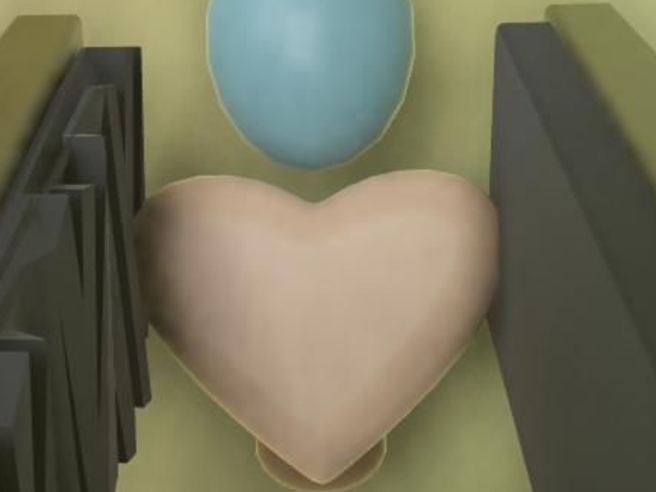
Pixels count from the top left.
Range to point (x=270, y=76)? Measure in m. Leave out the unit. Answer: 0.085
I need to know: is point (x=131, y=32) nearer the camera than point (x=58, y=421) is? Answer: nope
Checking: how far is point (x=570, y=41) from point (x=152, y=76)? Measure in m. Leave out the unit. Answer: 0.041
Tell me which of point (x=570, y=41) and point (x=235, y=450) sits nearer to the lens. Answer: point (x=570, y=41)
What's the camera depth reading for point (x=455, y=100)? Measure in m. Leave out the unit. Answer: 0.109
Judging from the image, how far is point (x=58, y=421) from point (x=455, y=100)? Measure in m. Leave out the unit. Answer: 0.058
